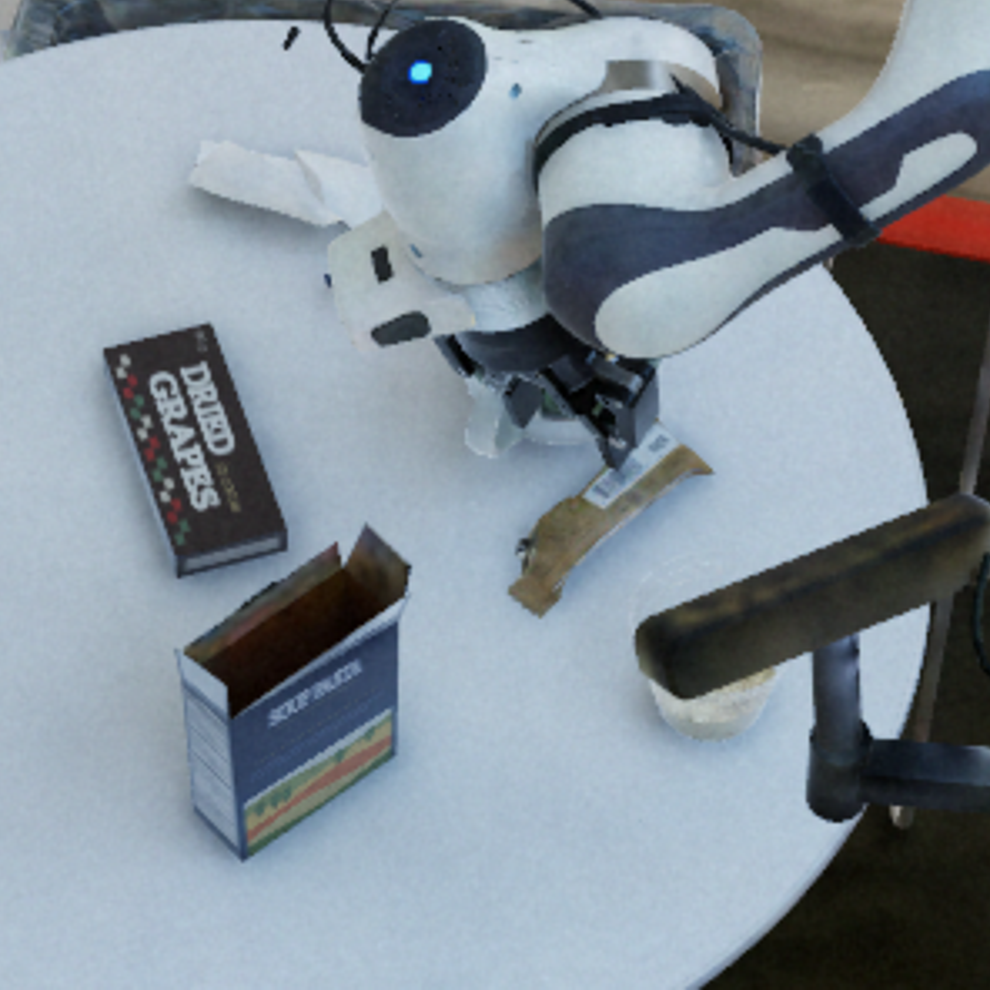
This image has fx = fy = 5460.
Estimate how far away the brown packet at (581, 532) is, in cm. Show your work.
Real size ≈ 13.8 cm
Opposite edges: (508, 594), (687, 444)
Size in pixels = sqrt((687 - 508)^2 + (594 - 444)^2) = 234 px
Distance = focal length * real size / size in pixels = 5460 * 13.8 / 234 = 322.0 cm
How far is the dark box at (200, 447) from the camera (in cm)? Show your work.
Real size ≈ 6.8 cm
Opposite edges: (137, 470), (250, 430)
Size in pixels = sqrt((250 - 137)^2 + (470 - 430)^2) = 120 px
Distance = focal length * real size / size in pixels = 5460 * 6.8 / 120 = 309.4 cm
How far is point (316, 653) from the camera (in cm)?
292.5
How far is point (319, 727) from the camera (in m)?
2.885
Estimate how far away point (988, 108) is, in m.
2.614
